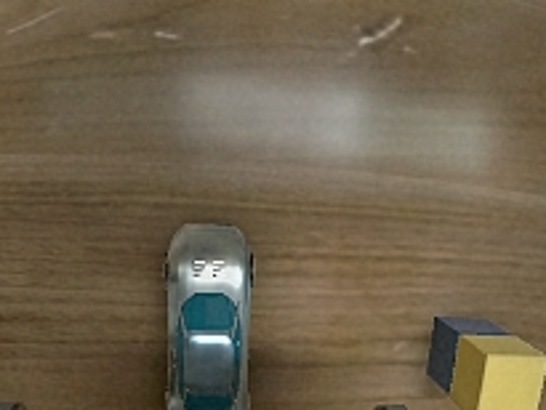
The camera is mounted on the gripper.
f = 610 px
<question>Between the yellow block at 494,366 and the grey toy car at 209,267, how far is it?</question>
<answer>11cm.</answer>
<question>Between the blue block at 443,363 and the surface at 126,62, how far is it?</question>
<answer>17cm.</answer>
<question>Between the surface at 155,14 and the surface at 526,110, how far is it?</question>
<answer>15cm.</answer>
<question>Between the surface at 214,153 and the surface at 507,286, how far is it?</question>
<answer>13cm.</answer>
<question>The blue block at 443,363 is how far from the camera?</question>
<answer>23cm.</answer>
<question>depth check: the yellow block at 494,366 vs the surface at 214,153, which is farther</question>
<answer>The surface at 214,153.</answer>
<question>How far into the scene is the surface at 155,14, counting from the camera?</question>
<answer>23cm.</answer>
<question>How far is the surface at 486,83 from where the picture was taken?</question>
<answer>24cm.</answer>
